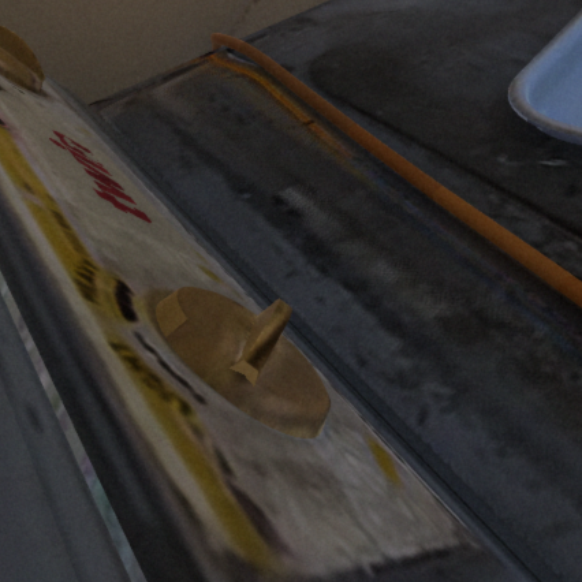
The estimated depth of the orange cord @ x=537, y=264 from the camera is 23.8 cm.
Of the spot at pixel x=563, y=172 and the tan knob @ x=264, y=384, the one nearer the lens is the tan knob @ x=264, y=384.
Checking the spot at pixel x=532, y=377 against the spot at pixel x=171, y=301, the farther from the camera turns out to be the spot at pixel x=532, y=377.
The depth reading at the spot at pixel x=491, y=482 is 20.3 cm.
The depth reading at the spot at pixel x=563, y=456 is 20.5 cm.
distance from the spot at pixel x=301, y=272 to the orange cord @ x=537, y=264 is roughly 10.2 cm
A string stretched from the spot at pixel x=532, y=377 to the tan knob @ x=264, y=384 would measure 13.8 cm.
